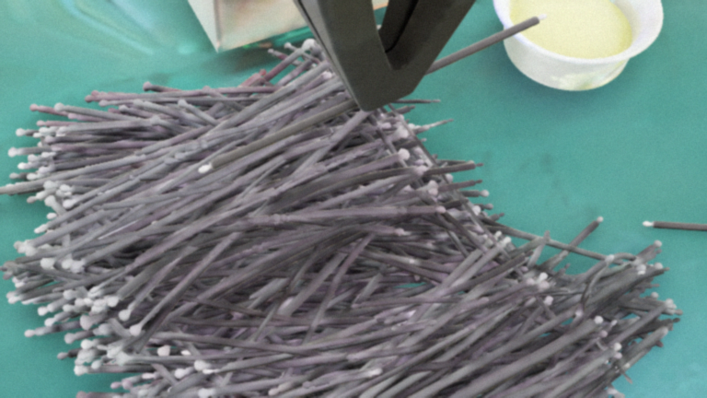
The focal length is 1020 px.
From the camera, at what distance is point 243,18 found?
323mm

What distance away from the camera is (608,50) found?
0.338 m

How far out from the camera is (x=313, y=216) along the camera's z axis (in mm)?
272

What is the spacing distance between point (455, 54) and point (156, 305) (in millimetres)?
99

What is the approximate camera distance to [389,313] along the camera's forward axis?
27.3 centimetres

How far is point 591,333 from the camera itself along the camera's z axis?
28.1cm

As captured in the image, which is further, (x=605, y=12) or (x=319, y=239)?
(x=605, y=12)

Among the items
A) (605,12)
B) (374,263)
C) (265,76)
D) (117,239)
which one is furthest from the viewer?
(605,12)

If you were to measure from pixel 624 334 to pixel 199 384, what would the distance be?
0.387 ft

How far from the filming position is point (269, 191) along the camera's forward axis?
27.1cm

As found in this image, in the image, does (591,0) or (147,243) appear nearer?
(147,243)

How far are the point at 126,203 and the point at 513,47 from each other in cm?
14.3

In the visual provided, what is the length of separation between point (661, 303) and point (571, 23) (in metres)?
0.105

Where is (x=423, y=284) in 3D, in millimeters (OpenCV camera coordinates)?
(20, 24, 288)

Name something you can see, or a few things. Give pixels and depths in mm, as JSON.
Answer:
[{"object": "thin dark rod", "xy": [329, 114], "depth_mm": 239}]

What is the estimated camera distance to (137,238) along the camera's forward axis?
10.22 inches

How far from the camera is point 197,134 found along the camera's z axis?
0.285 m

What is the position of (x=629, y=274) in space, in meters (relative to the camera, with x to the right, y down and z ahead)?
(0.078, 0.021, 0.290)
